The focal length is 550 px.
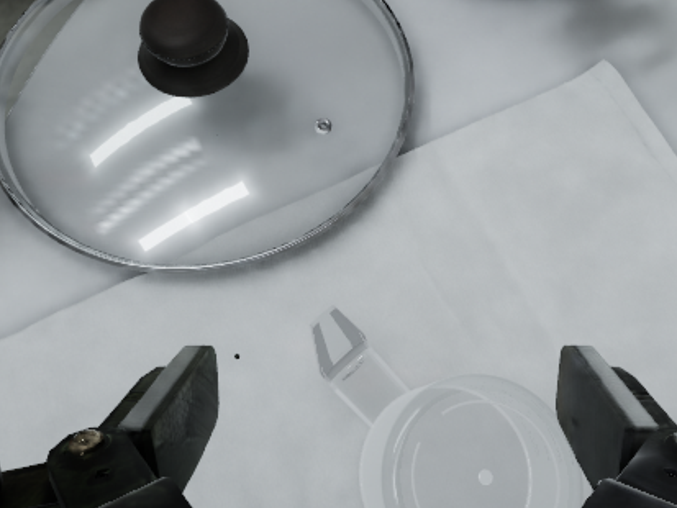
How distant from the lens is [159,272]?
11.31 inches

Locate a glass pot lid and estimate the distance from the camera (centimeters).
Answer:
[141,46], 31.5 centimeters

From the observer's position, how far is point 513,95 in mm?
340

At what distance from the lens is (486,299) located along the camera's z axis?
285mm

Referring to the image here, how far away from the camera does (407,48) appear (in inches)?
13.18

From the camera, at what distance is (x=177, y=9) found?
0.949ft

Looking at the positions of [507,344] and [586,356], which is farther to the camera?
[507,344]

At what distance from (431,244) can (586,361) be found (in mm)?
185

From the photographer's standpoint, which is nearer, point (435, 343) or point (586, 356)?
point (586, 356)

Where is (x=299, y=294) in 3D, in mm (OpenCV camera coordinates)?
(-20, 21, 290)

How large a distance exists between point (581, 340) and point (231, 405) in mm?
179

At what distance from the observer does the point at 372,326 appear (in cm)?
28.5

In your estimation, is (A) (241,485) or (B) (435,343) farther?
(B) (435,343)

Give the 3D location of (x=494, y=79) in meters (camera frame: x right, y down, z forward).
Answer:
(0.100, -0.112, 0.345)

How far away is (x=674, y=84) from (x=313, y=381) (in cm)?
29.6

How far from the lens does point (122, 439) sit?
9.8cm

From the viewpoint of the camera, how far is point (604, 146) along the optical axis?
1.043 ft

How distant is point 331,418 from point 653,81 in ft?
0.96
